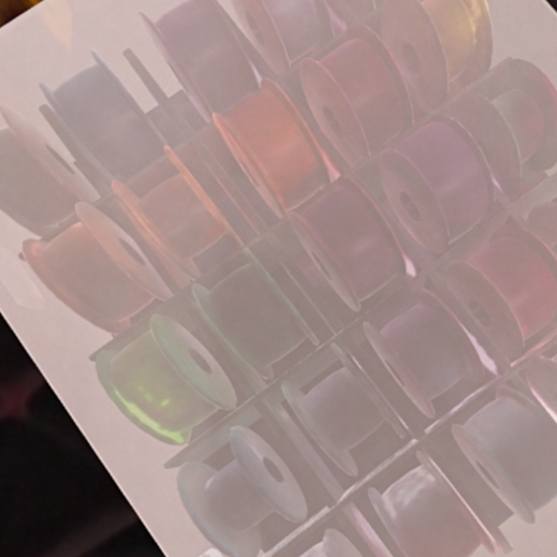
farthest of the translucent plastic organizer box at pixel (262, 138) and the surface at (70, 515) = surface at (70, 515)
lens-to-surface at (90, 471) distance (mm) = 116
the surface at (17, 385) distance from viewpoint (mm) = 131
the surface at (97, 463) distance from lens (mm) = 117
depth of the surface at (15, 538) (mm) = 115
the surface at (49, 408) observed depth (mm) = 126
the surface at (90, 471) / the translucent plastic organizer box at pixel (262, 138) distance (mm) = 97
